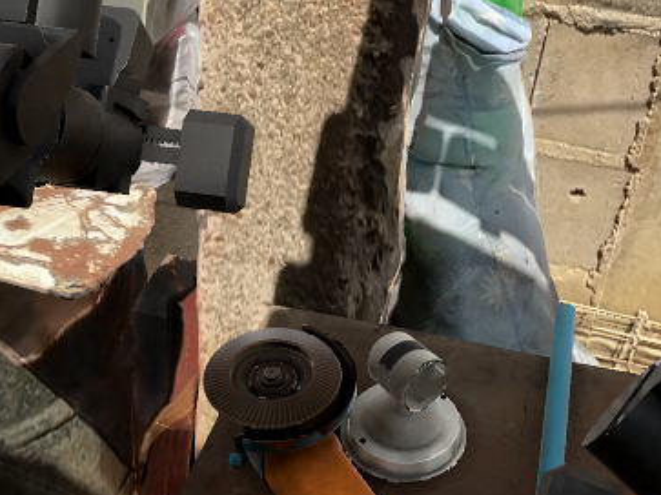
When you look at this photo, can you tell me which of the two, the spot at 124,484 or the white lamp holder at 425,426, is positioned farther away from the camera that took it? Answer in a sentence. It would be the spot at 124,484.
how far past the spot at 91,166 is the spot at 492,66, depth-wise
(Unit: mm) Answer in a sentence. My estimate is 578 mm.
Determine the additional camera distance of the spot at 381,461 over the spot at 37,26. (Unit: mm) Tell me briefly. About 327 mm further away.
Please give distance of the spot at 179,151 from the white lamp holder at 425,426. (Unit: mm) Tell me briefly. Roughly 360 mm.
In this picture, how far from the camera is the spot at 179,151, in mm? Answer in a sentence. The camera is 622 mm from the spot at 179,151.
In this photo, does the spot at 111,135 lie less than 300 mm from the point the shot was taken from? No
